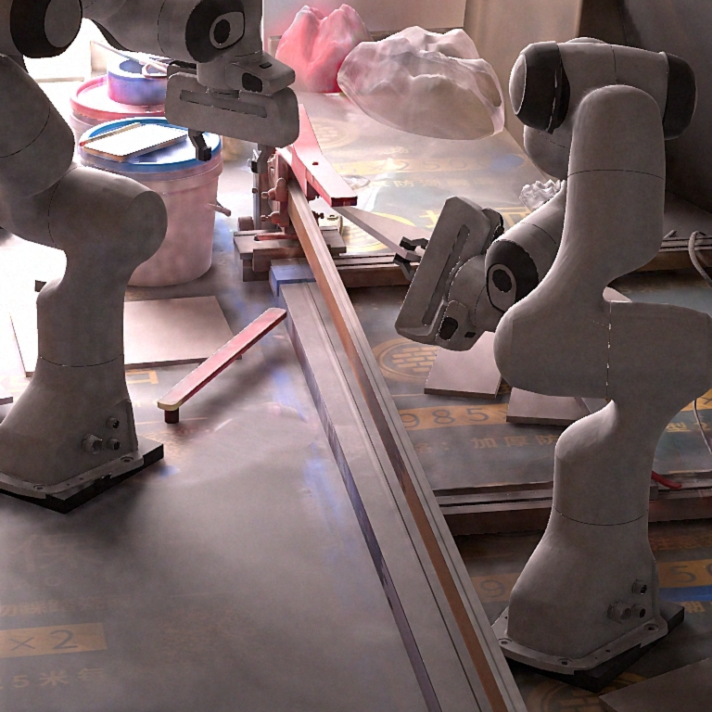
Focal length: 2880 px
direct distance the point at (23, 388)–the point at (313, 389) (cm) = 40
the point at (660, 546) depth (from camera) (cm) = 355
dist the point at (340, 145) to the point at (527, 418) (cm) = 115
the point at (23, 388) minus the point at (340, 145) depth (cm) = -94
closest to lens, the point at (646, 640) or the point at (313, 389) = point at (646, 640)
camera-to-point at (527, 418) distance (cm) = 388
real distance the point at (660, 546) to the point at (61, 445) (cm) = 76
